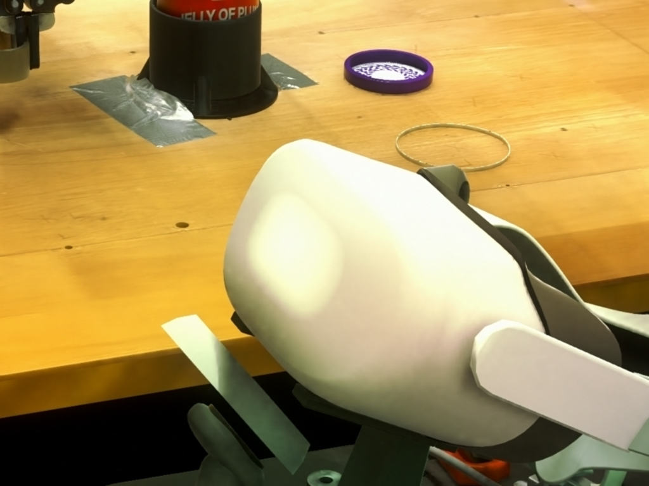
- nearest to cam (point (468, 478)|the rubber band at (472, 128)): point (468, 478)
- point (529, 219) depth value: 1488 millimeters
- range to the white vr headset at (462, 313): 952 millimeters
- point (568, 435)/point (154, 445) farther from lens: point (154, 445)
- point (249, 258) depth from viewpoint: 1026 millimeters
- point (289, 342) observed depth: 985 millimeters
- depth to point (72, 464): 2393 millimeters
